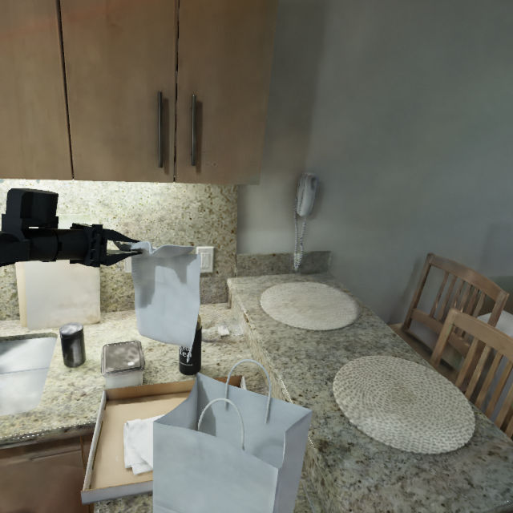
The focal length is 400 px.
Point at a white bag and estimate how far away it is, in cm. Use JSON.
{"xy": [189, 455], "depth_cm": 68.1}
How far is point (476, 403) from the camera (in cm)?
138.9
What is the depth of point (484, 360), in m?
1.371
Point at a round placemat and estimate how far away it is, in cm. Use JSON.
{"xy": [373, 388], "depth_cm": 113.9}
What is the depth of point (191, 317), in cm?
87.4
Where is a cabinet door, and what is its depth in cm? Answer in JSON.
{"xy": [115, 48], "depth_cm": 104.3}
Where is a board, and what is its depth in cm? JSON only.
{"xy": [23, 312], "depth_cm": 144.4}
